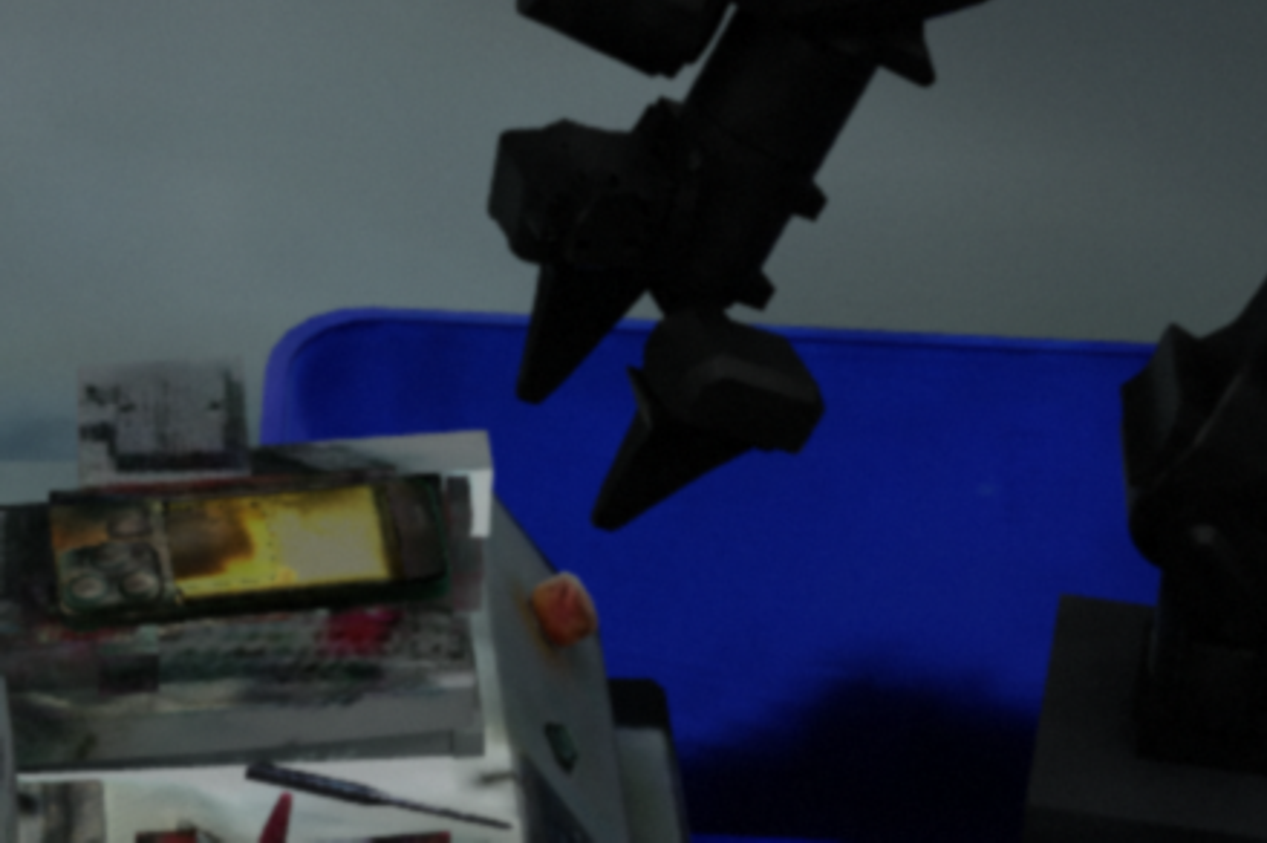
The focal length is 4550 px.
Query: Need the phone located at (255,538)'s length.
A: 0.09 metres
B: 0.16 metres
C: 0.03 metres
D: 0.05 metres
Result: B
Query: The phone located at (255,538) is how far from the camera?
A: 3.95 metres
B: 1.85 metres
Result: B
